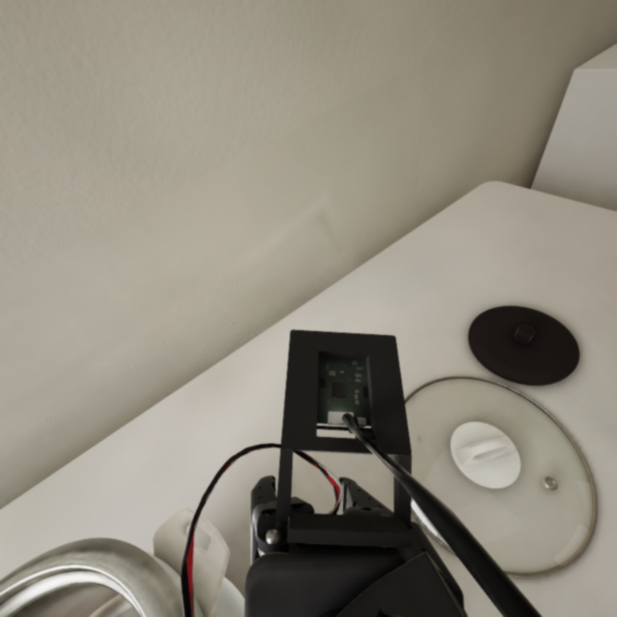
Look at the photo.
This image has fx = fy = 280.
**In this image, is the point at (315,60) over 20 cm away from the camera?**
Yep.

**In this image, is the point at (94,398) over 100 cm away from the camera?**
Nope.

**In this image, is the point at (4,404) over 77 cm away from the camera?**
Nope.

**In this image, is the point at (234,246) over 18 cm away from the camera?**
Yep.

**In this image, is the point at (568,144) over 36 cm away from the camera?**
Yep.

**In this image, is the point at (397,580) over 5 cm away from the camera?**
Yep.

